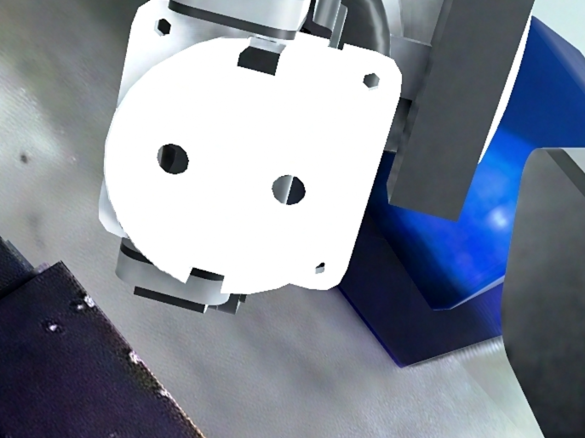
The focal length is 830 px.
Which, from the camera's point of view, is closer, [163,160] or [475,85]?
[163,160]

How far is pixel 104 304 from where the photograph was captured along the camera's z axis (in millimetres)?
1907

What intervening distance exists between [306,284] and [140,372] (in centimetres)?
44.1

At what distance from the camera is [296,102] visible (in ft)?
0.416

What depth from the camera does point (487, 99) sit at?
282 mm

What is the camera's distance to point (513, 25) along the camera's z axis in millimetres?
274

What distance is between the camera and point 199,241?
13.5 cm

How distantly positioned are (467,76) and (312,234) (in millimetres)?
165

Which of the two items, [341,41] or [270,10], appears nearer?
[270,10]

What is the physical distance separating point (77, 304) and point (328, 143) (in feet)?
1.524

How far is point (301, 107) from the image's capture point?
5.00 inches

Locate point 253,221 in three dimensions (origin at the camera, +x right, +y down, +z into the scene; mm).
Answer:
(-6, 0, 134)

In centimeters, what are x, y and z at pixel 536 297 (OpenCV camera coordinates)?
(2.1, 0.7, 7.4)

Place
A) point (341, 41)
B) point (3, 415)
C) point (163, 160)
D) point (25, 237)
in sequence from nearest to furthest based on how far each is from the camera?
point (163, 160) → point (341, 41) → point (3, 415) → point (25, 237)

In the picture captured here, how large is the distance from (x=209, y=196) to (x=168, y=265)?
0.047 feet

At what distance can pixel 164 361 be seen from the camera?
1956 millimetres

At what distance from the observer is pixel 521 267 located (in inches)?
3.05
